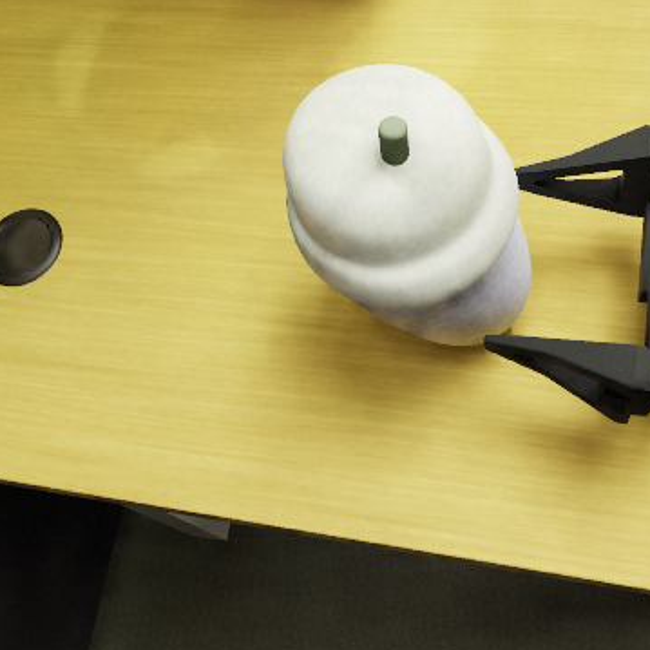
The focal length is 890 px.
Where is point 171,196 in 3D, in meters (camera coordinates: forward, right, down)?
(0.593, -0.104, -0.088)

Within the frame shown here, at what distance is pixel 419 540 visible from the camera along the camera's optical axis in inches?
19.41

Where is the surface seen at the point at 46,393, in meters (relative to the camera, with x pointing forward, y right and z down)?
(0.560, -0.171, 0.040)

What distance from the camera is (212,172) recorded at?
1.947 feet

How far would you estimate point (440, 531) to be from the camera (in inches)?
19.39

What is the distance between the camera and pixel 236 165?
1.943ft

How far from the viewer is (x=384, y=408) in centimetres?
52.0

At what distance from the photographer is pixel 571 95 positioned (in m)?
0.566

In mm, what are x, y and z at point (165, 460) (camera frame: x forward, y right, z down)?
(532, -92, 76)

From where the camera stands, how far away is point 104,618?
1.258 m

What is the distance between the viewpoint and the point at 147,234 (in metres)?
0.586

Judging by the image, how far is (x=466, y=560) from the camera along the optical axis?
49.3 cm
